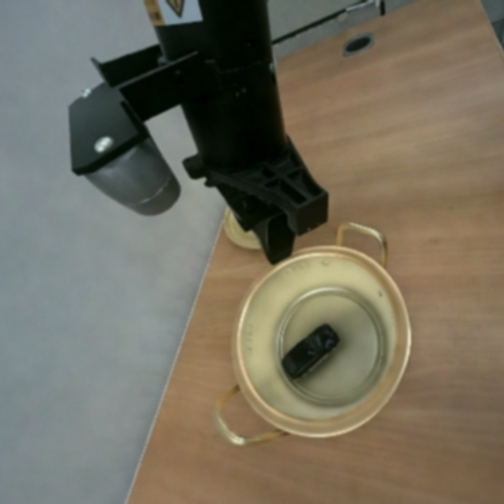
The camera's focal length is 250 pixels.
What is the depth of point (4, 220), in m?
0.20
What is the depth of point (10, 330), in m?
0.20
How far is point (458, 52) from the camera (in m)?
0.43
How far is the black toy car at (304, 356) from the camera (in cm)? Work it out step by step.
Real size ~ 6.7 cm
Opposite edges: (286, 373), (334, 329)
Size in the image = sqrt((334 - 286)**2 + (373 - 329)**2) = 65 px
Distance from the camera = focal length * real size / size in the image = 250 * 6.7 / 65 = 25.8 cm
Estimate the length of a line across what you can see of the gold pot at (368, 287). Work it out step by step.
Real size ~ 16.3 cm
Opposite edges: (232, 363), (407, 307)
Size in the image = sqrt((407 - 232)**2 + (363 - 307)**2) = 184 px
